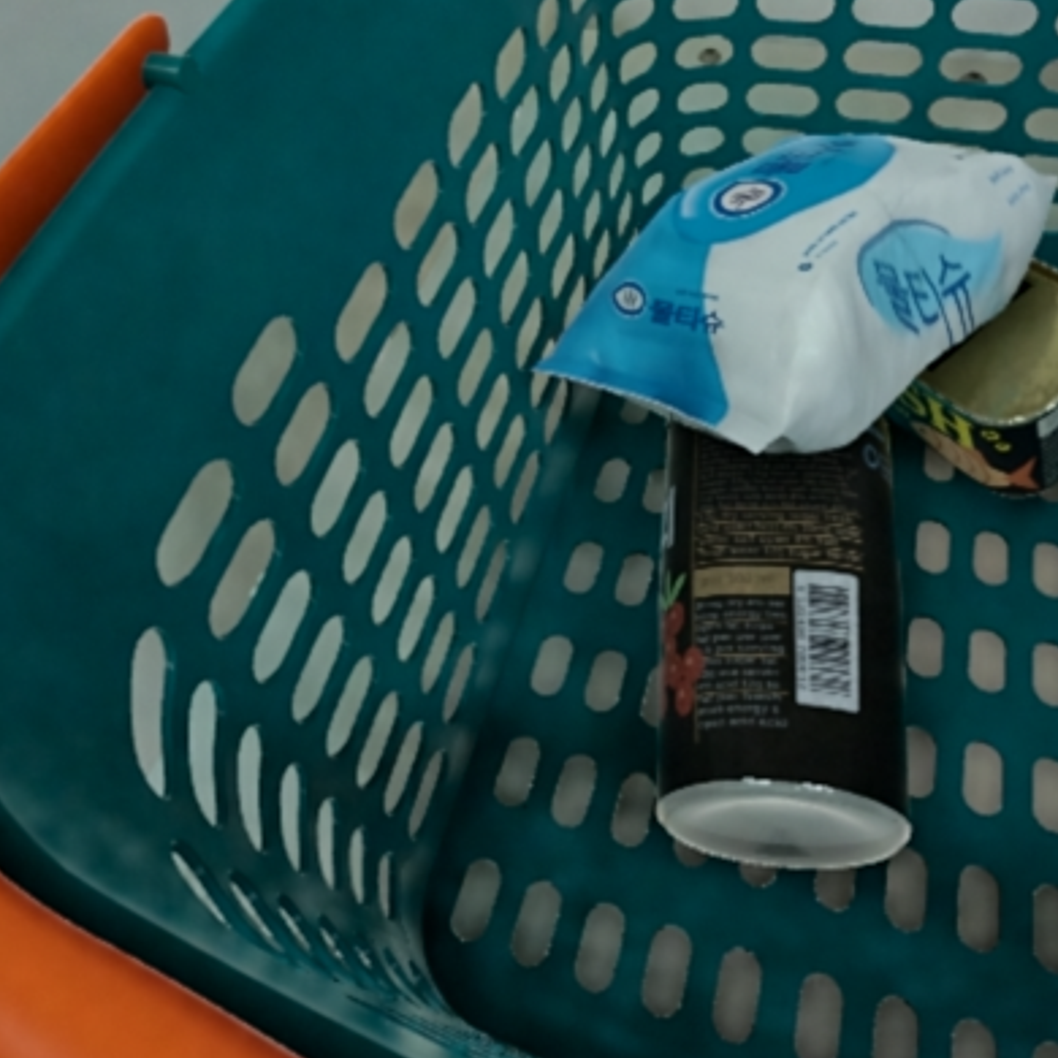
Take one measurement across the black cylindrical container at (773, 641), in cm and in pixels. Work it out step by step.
Real size: about 6.1 cm
Endpoints: (659, 646), (902, 637)
Apparent size = sqrt((902 - 659)^2 + (646 - 637)^2) = 243 px
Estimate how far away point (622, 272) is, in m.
0.27
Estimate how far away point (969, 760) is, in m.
0.28
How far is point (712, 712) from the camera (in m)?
0.23
